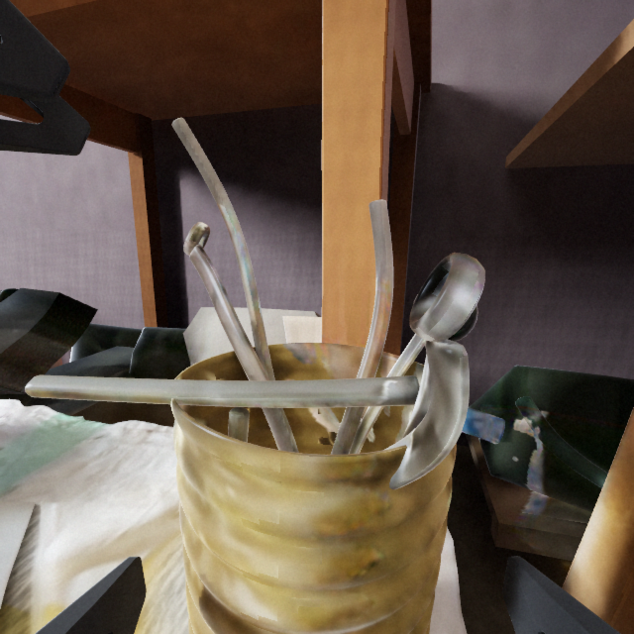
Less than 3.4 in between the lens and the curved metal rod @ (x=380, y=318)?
No.
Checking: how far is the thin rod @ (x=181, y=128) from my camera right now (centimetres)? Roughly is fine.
14 cm.
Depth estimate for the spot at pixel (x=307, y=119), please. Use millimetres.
793 mm.
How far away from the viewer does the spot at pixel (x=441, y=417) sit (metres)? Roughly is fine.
0.07 m.
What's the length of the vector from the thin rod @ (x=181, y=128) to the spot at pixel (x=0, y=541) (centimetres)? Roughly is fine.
26 cm.
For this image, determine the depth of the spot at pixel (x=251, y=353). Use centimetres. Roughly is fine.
14 cm.
